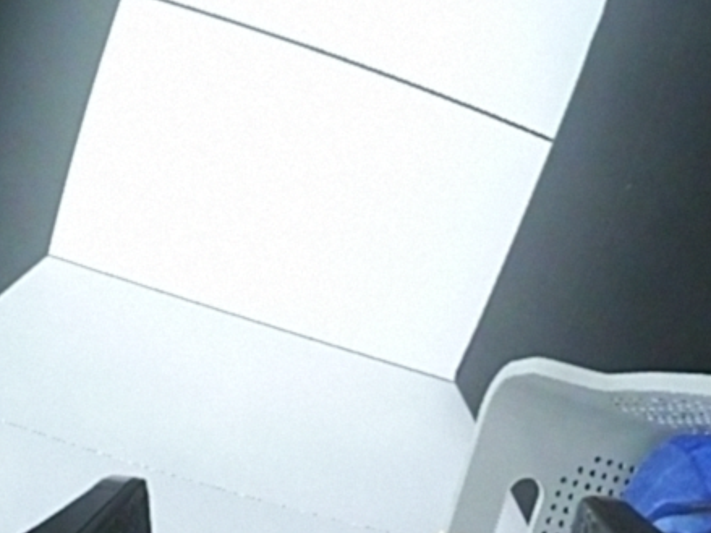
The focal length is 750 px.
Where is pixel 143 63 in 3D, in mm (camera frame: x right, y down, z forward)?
(-298, -287, 1009)

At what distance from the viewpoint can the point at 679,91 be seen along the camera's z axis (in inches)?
29.23

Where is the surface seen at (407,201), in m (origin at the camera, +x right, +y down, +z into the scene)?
(0.075, -0.094, 1.092)

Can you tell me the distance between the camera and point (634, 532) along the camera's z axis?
98 mm

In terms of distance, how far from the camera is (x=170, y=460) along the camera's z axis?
0.670 metres

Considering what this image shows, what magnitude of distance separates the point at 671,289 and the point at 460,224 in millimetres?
480

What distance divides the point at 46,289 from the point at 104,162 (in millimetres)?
209

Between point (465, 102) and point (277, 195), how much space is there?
0.988 feet

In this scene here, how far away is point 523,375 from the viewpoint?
1.472 feet

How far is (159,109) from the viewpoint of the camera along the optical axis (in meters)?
1.028

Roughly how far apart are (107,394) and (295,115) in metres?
0.489

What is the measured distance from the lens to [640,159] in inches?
31.04

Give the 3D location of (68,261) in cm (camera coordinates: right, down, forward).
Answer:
(-42.9, -1.0, 107.3)

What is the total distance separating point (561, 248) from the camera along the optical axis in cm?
92.6

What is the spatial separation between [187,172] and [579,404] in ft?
2.397

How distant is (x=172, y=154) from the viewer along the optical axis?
1.046 meters

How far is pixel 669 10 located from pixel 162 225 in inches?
29.38

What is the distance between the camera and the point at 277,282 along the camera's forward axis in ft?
3.637
